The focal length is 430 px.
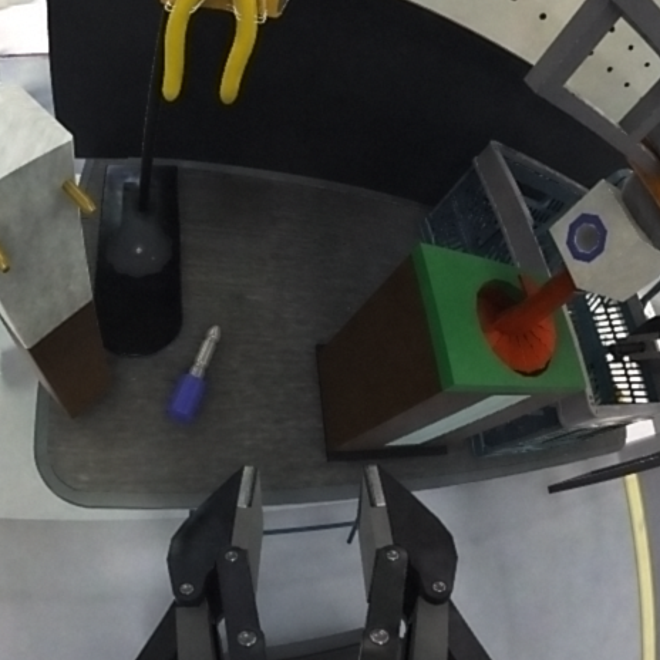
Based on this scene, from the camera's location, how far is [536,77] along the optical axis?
0.328ft

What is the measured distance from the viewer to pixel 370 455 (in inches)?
13.82

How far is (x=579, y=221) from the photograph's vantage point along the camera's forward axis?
177 mm

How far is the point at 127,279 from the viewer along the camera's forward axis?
0.339 meters

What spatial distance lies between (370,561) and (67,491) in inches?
9.84

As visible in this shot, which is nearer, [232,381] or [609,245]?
[609,245]

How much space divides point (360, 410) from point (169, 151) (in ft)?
1.100

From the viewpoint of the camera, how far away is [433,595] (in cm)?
8.8

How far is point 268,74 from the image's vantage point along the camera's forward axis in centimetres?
34.9

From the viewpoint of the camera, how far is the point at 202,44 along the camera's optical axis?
30.5 centimetres

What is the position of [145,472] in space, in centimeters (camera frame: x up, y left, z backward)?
(-10.4, 13.6, -28.1)

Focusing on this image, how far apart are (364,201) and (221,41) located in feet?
0.852

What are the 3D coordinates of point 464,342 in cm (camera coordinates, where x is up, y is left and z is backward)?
(-0.6, -7.2, -22.0)

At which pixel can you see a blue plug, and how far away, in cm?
[184, 408], 29.3 cm

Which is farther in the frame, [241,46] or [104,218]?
[104,218]

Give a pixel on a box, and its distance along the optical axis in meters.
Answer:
(420, 325), 0.237 meters

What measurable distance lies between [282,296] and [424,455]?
19.8 cm

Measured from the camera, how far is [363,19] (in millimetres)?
305
